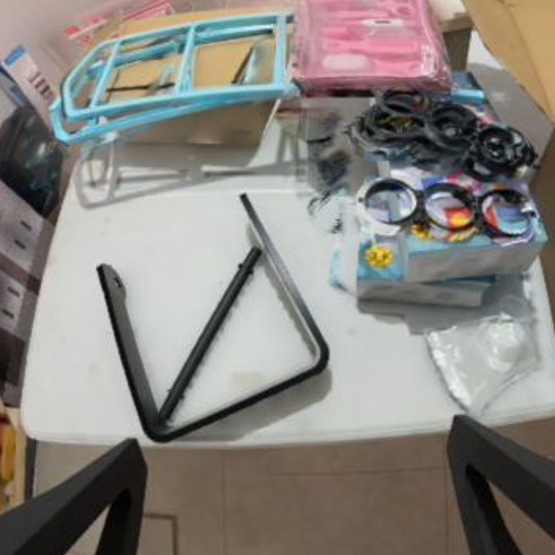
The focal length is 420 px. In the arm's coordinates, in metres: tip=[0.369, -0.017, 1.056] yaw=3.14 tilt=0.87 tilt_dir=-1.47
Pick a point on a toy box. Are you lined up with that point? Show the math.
Toy box: pixel (376, 283)
Spot straight below the gripper: (346, 481)
Gap right in the image ≈ 0.057 m
Gap up in the image ≈ 0.187 m
Image right, in the arm's axes = (cos(yaw), sin(yaw)) = (cos(3.14), sin(3.14)) = (-1.000, 0.002)
Image up, in the arm's axes = (-sin(yaw), cos(yaw)) = (-0.002, -1.000)
Move = gap right × image right + gap up × image up = 0.057 × (-1.000, 0.002) + 0.187 × (-0.002, -1.000) = (-0.057, -0.187) m
Goal = tip + move = (0.369, -0.017) + (-0.057, -0.187) = (0.312, -0.204) m
Distance to move = √((-0.057)² + (-0.187)²) = 0.195 m
Lined up (within 0.02 m)? 0.195 ≥ 0.02, so no
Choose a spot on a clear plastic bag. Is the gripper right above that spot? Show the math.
Clear plastic bag: pixel (483, 363)
Spot straight below the gripper: (346, 481)
Gap right in the image ≈ 0.161 m
Gap up in the image ≈ 0.096 m
Image right, in the arm's axes = (cos(yaw), sin(yaw)) = (cos(3.14), sin(3.14)) = (-1.000, 0.002)
Image up, in the arm's axes = (-sin(yaw), cos(yaw)) = (-0.002, -1.000)
Move = gap right × image right + gap up × image up = 0.161 × (-1.000, 0.002) + 0.096 × (-0.002, -1.000) = (-0.161, -0.096) m
Goal = tip + move = (0.369, -0.017) + (-0.161, -0.096) = (0.208, -0.113) m
Distance to move = √((-0.161)² + (-0.096)²) = 0.187 m
Lined up (within 0.02 m)? 0.187 ≥ 0.02, so no
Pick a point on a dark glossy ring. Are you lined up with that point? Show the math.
Dark glossy ring: pixel (369, 119)
Spot straight below the gripper: (346, 481)
Gap right in the image ≈ 0.067 m
Gap up in the image ≈ 0.322 m
Image right, in the arm's axes = (cos(yaw), sin(yaw)) = (cos(3.14), sin(3.14)) = (-1.000, 0.002)
Image up, in the arm's axes = (-sin(yaw), cos(yaw)) = (-0.002, -1.000)
Move = gap right × image right + gap up × image up = 0.067 × (-1.000, 0.002) + 0.322 × (-0.002, -1.000) = (-0.068, -0.322) m
Goal = tip + move = (0.369, -0.017) + (-0.068, -0.322) = (0.301, -0.339) m
Distance to move = √((-0.068)² + (-0.322)²) = 0.329 m
Lined up (within 0.02 m)? 0.329 ≥ 0.02, so no
